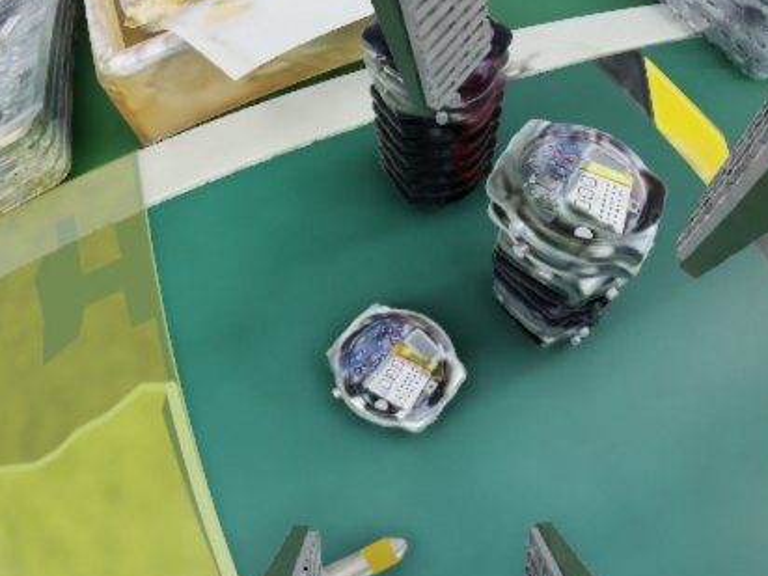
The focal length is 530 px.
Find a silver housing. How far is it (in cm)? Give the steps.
Location: (399, 388)
Opposite edges: (345, 331), (445, 404)
Size in pixels = sqrt((445 - 345)**2 + (404 - 331)**2) = 124 px
Real size ~ 4.6 cm
Depth = focal length * real size / size in pixels = 530 * 4.6 / 124 = 19.7 cm
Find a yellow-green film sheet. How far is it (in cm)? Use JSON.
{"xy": [56, 541], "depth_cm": 16.0}
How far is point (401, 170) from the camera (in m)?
0.213
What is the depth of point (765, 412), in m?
0.187
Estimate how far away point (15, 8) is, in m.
0.281
